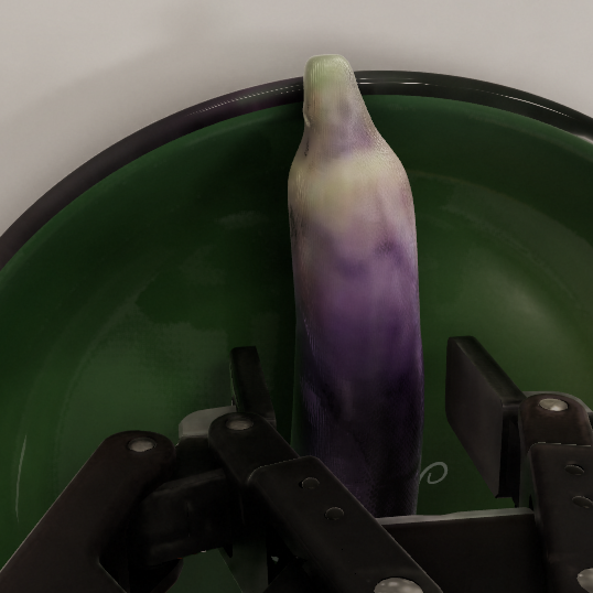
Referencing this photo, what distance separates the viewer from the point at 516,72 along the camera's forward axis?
0.215 meters

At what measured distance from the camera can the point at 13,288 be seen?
0.188 m

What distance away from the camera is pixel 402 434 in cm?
19.1

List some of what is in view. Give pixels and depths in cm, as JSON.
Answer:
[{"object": "purple eggplant", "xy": [356, 265], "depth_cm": 17.3}]

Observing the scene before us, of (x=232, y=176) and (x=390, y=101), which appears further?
(x=232, y=176)

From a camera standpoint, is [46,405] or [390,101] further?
[46,405]

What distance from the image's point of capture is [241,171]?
0.665 feet

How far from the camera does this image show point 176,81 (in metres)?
0.206

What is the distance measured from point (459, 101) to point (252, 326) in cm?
7.8

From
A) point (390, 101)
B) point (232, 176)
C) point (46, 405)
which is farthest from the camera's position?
point (46, 405)

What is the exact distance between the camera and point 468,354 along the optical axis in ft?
0.650

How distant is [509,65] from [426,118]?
0.134 ft

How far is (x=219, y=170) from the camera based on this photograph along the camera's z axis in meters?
0.199

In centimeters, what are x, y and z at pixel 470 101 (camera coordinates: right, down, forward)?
(3.6, -4.1, 18.4)

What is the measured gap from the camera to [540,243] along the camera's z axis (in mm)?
225

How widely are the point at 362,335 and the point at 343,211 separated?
27 millimetres

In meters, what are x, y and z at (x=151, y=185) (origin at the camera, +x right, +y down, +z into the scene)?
(-0.032, -0.025, 0.190)

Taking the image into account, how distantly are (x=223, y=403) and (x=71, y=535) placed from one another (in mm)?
104
